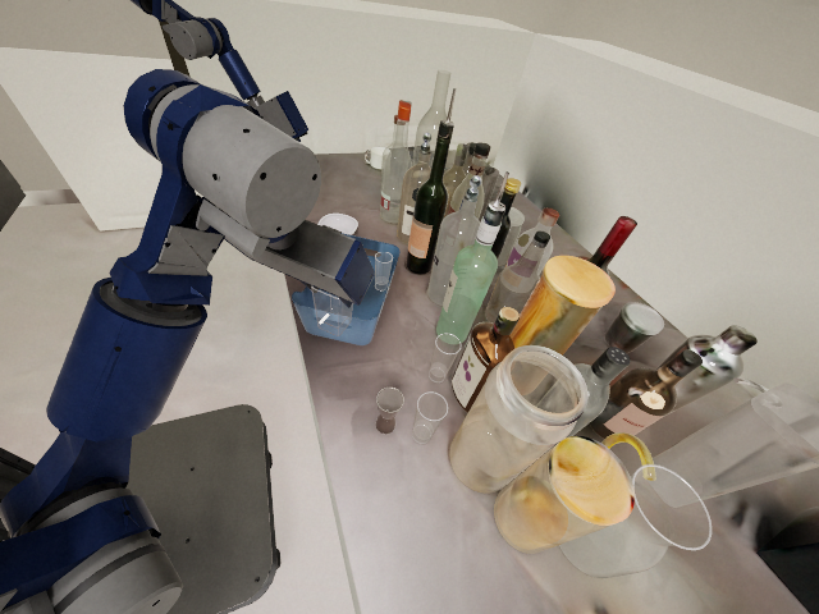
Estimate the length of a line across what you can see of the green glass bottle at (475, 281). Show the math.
Physical size ≈ 7.0 cm
Edge pixels: (451, 273), (489, 286)
Apparent size = √((489 - 451)² + (286 - 273)²) = 40 px
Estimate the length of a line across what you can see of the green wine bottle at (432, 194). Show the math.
Physical size ≈ 30.8 cm
Edge pixels: (418, 274), (441, 143)
Apparent size = √((441 - 418)² + (274 - 143)²) = 133 px
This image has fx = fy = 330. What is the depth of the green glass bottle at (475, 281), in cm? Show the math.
Distance = focal length × physical size / apparent size = 330 × 7.0 / 40 = 57.8 cm
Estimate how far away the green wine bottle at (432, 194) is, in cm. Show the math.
Distance = focal length × physical size / apparent size = 330 × 30.8 / 133 = 76.4 cm
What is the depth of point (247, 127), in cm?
16.1
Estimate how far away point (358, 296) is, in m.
0.37
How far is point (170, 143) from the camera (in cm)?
16.2
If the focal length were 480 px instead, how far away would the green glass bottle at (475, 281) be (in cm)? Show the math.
Distance = focal length × physical size / apparent size = 480 × 7.0 / 40 = 84.0 cm
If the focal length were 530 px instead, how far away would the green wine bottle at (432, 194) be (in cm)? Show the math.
Distance = focal length × physical size / apparent size = 530 × 30.8 / 133 = 122.7 cm
